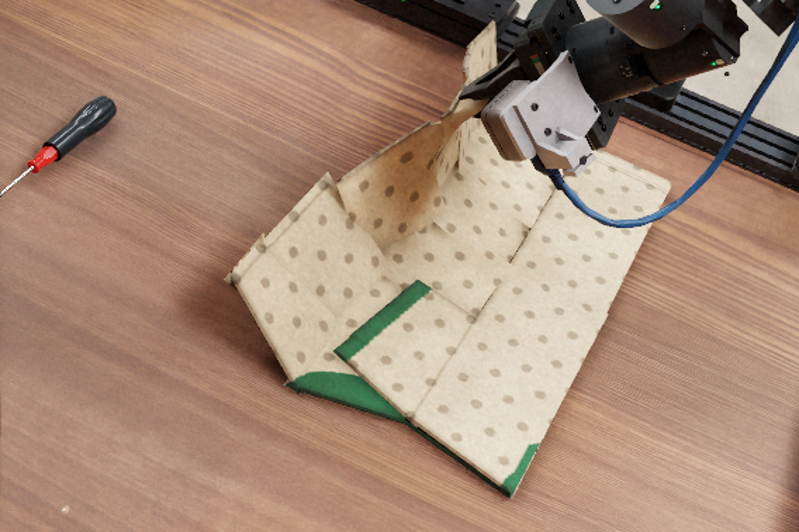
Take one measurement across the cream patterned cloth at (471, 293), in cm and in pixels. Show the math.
Real size ≈ 22.4 cm
Endpoints: (356, 167), (565, 396)
Size in pixels = √((565 − 356)² + (396 − 167)²) = 310 px
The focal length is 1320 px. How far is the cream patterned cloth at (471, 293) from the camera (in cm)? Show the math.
Depth = focal length × real size ÷ size in pixels = 1320 × 22.4 ÷ 310 = 95.4 cm
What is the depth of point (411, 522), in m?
0.859
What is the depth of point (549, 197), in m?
1.107
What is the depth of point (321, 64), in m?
1.180
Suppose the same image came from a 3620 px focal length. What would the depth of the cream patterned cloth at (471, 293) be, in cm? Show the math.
Depth = focal length × real size ÷ size in pixels = 3620 × 22.4 ÷ 310 = 261.6 cm
